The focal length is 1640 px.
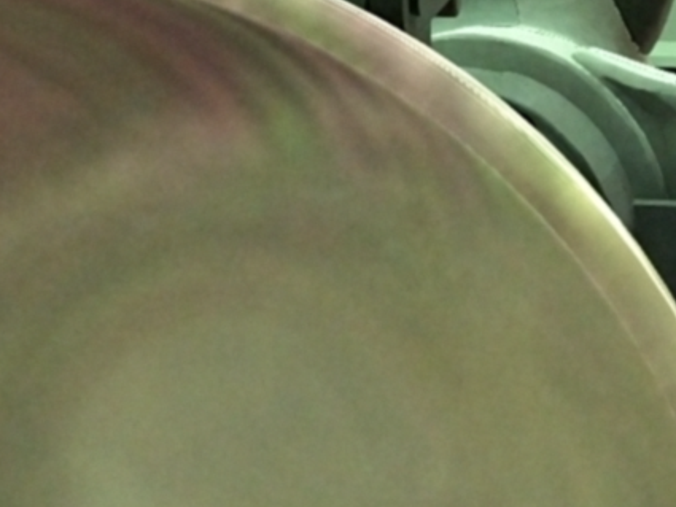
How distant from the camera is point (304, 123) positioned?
0.167m

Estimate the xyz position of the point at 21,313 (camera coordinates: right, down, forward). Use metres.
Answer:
(-0.035, 0.007, 0.187)

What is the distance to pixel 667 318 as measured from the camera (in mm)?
117

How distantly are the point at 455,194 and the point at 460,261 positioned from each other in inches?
0.40

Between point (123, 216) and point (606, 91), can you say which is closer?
point (123, 216)

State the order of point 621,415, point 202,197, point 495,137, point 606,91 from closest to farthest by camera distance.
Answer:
point 495,137 < point 621,415 < point 202,197 < point 606,91

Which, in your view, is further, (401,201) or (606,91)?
(606,91)

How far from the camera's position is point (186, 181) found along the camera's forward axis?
17.8 cm

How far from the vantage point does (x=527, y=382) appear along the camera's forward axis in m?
0.171

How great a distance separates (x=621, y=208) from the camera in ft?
1.027

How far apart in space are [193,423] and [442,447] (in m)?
0.029

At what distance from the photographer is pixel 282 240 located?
0.179m

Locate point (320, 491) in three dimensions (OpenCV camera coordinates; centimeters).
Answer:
(-0.2, 2.7, 18.4)

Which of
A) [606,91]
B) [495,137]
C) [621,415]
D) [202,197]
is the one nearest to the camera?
[495,137]

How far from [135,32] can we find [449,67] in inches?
1.76

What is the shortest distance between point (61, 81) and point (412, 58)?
0.191 feet

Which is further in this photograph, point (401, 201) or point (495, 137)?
point (401, 201)

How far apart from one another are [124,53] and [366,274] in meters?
0.036

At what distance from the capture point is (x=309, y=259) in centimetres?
17.9

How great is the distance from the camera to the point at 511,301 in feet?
0.551

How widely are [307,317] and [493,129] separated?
0.220ft

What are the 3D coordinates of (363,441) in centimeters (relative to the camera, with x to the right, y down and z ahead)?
(0.3, 2.1, 18.2)

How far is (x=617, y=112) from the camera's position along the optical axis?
0.342m
